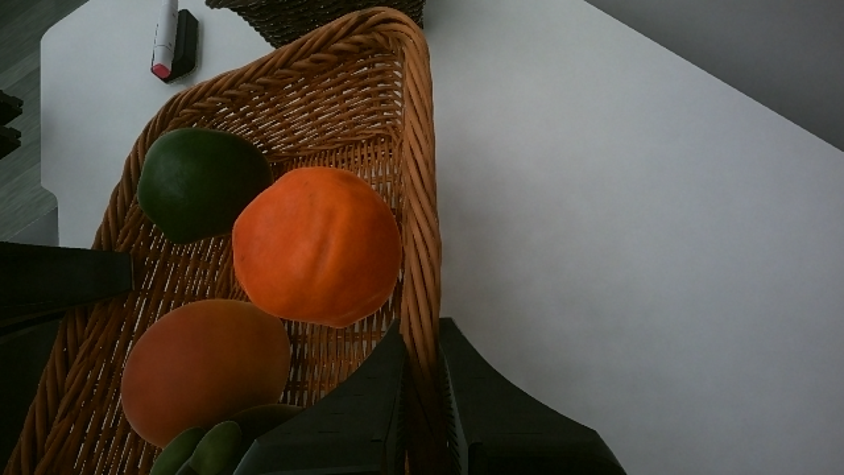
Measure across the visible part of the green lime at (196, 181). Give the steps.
Physical size ~ 6.7 cm
Endpoints: (159, 228), (236, 134)
Apparent size = sqrt((236 - 159)**2 + (228 - 134)**2) = 122 px
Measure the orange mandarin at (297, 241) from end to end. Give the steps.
Physical size ~ 7.1 cm
Endpoints: (232, 230), (400, 259)
Apparent size = sqrt((400 - 232)**2 + (259 - 230)**2) = 170 px
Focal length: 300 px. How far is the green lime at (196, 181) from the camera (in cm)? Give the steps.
Depth = focal length * physical size / apparent size = 300 * 6.7 / 122 = 16.5 cm
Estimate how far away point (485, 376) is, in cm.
7.3
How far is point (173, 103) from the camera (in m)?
0.20
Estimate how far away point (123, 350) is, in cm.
16.4
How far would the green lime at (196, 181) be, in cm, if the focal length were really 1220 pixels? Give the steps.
Depth = focal length * physical size / apparent size = 1220 * 6.7 / 122 = 67.0 cm
